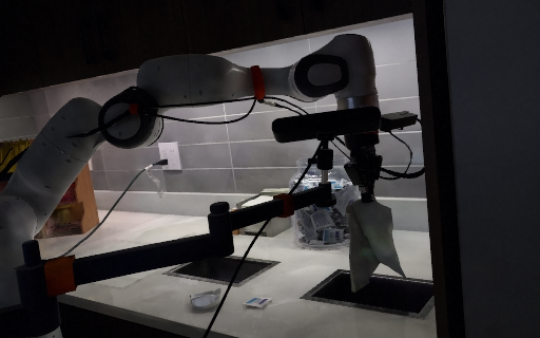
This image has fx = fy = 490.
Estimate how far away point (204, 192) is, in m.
2.057
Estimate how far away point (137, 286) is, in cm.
134.0
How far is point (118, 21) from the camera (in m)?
1.650
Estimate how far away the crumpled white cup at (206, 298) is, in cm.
112.2
